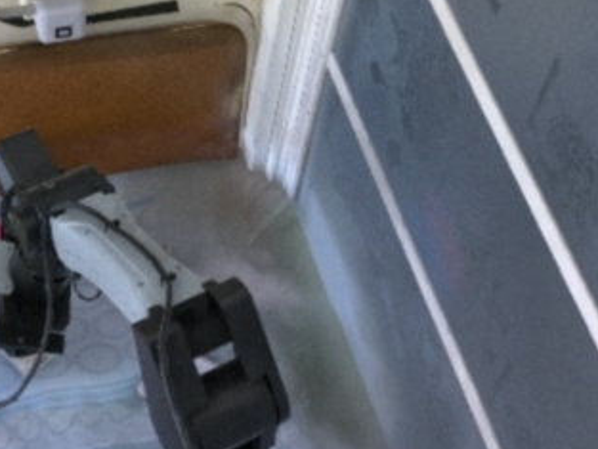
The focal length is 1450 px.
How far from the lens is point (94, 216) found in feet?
3.870

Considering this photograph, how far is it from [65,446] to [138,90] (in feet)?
1.293

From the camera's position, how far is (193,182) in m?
1.717

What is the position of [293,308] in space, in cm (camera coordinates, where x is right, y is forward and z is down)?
(-0.7, 164.8, 9.5)

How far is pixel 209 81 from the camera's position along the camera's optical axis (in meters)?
1.617

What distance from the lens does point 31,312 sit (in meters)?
1.369

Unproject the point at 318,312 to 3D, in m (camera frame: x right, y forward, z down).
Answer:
(0.022, 1.660, 0.100)

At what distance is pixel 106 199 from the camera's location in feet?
3.978

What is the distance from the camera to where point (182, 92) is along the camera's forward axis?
1618 mm

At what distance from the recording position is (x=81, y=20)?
55.19 inches

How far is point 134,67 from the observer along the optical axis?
1.557 meters

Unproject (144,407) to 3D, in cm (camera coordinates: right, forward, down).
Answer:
(-16.5, 154.0, 19.5)

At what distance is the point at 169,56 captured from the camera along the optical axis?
1.559 meters
